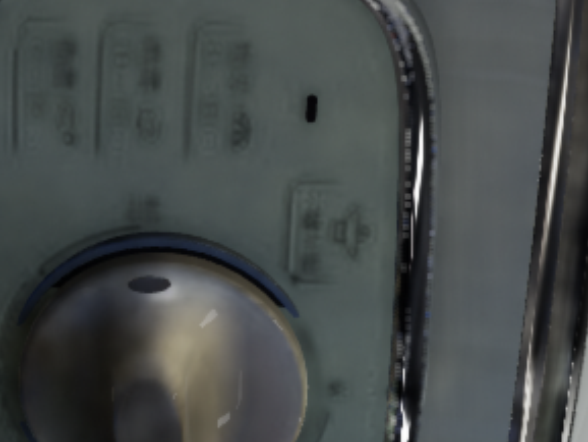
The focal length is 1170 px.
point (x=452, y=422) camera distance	17 centimeters
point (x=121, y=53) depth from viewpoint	15 centimeters
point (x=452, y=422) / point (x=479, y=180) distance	4 centimeters
